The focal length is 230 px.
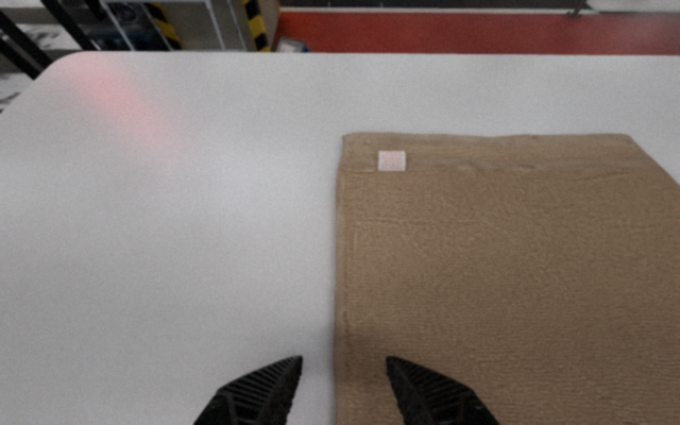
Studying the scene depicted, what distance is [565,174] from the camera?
0.225m

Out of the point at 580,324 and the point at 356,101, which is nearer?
the point at 580,324

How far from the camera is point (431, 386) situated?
0.106 meters

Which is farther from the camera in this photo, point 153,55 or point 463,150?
point 153,55

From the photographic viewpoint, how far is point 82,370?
0.154 meters

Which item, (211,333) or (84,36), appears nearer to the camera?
(211,333)

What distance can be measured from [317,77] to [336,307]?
0.967 feet

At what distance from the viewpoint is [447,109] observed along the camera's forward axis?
0.282m

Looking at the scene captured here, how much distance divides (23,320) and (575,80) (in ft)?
2.076

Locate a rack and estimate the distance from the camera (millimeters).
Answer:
(128, 1), 1156 millimeters

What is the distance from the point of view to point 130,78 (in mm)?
307

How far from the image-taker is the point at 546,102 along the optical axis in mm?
290

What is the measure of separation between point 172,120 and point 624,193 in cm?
47.5

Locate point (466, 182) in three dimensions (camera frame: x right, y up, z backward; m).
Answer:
(0.121, 0.029, -0.218)

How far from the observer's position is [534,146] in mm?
247

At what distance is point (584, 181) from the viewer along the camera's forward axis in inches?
8.69

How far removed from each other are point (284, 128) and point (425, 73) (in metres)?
0.214

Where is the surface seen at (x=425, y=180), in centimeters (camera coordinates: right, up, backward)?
(8.3, 3.1, -22.0)
